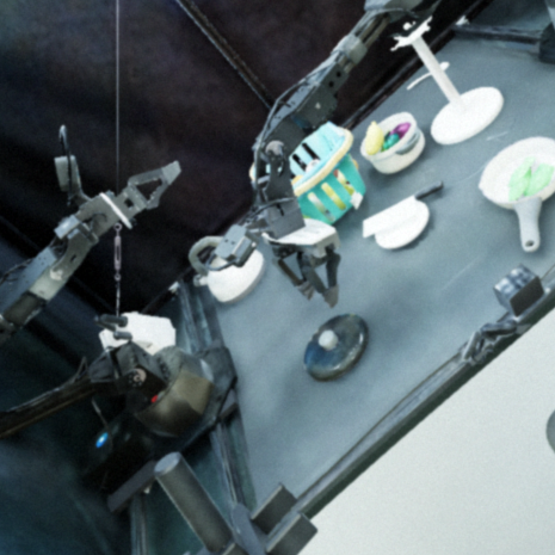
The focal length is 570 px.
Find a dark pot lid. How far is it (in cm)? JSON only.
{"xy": [321, 350], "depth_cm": 84.4}
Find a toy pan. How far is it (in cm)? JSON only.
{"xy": [489, 184], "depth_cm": 84.6}
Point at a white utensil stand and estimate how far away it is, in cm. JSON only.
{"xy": [449, 124], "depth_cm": 104.8}
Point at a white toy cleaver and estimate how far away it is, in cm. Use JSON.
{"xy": [380, 220], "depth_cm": 97.7}
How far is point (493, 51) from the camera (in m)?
1.162
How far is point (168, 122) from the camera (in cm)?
123.1
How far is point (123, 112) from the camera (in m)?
1.198
